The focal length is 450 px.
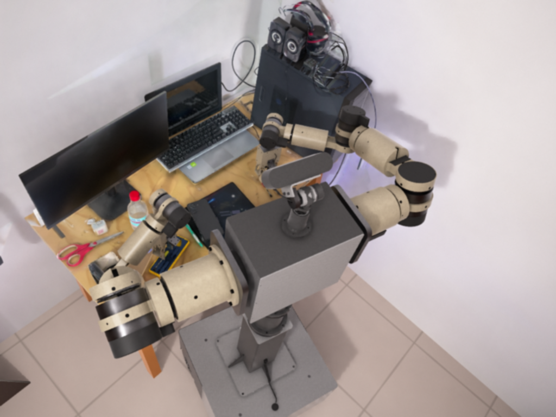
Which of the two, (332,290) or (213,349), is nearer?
(213,349)

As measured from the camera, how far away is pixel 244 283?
98.2cm

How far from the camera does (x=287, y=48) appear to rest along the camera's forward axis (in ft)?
5.447

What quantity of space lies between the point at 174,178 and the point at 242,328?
0.639 meters

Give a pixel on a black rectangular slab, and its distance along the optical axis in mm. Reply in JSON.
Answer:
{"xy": [202, 218], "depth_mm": 1669}

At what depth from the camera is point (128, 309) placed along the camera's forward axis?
3.080 ft

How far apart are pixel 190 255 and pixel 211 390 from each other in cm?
57.8

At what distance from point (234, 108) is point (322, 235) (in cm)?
110.3

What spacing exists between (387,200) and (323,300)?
4.200ft

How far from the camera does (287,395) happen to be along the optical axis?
179.0cm

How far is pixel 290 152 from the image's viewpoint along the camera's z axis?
1.937m

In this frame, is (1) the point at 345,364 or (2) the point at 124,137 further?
(1) the point at 345,364

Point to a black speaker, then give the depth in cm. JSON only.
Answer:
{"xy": [293, 41], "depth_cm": 162.6}

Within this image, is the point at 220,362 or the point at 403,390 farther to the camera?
the point at 403,390

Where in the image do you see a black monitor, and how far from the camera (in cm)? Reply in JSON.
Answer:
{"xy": [126, 150], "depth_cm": 151.0}

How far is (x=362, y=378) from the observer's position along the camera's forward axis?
2.172 meters

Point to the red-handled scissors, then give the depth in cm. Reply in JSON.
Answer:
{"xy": [81, 248], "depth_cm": 153.7}

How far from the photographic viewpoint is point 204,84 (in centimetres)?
182.9

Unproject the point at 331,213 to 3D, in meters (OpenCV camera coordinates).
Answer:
(0.132, 0.011, 1.100)

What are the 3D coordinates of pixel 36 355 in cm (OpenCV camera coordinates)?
(-109.6, 66.9, 202.8)

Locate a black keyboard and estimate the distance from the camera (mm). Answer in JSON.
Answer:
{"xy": [230, 118], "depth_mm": 1937}

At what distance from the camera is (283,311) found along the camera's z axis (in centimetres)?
137.3
